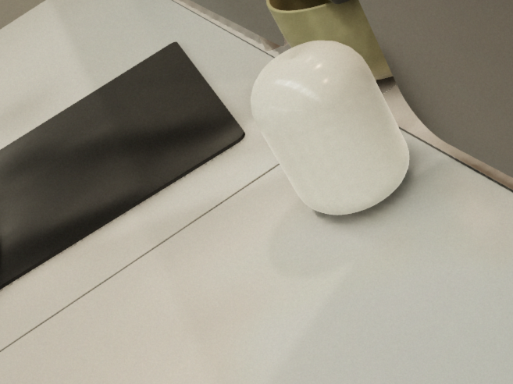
Width-wise, the white rounded cylinder at 315,110 comes in at 7.1 cm.
Taking its longest dimension, the white rounded cylinder at 315,110 measures about 10.3 cm.
